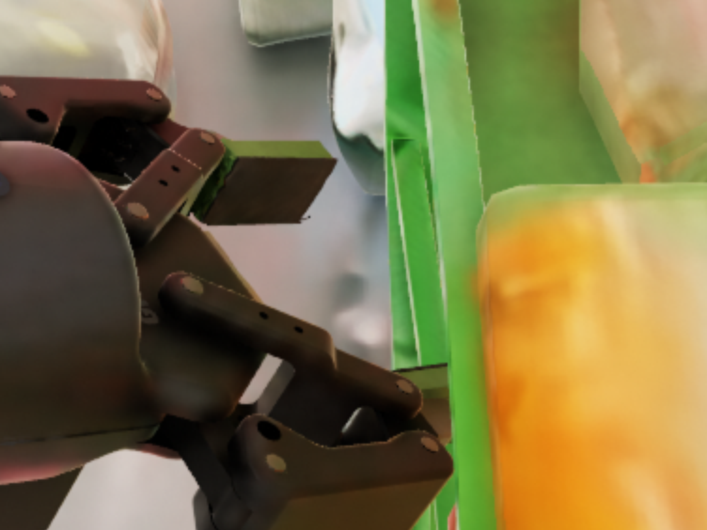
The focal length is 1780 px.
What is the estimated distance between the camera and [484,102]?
1.436 feet

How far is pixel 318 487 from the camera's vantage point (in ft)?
1.227

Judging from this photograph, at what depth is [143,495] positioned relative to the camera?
0.733 meters

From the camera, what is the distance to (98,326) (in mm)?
361

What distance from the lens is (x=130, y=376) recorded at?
37.0 centimetres

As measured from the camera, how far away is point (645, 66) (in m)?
0.422

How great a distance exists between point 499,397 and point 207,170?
145 mm

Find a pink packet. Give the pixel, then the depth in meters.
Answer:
(662,94), 0.418 meters

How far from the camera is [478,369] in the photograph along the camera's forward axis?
345 mm

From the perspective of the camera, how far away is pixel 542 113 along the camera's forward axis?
1.428 feet

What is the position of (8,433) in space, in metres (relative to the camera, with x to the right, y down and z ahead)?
(-0.069, 0.034, 0.355)

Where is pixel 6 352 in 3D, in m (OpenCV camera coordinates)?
(-0.068, 0.017, 0.346)
